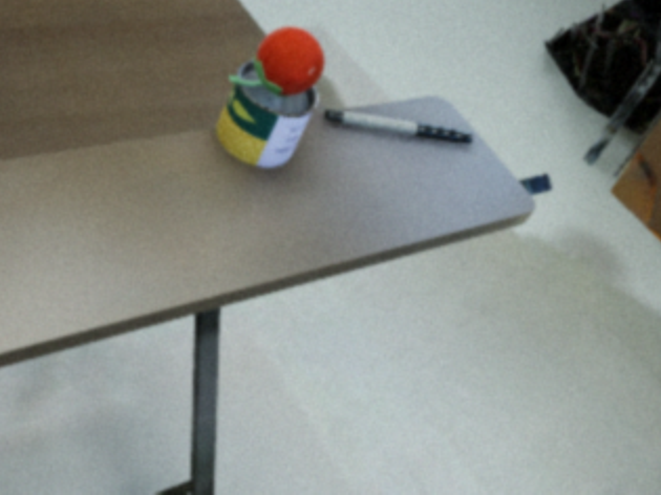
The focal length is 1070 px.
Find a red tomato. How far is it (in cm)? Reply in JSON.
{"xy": [286, 72], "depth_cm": 77.7}
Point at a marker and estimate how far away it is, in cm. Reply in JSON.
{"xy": [345, 120], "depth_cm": 89.8}
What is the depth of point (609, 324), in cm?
213.8
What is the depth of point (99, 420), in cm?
157.4
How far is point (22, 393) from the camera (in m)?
1.563
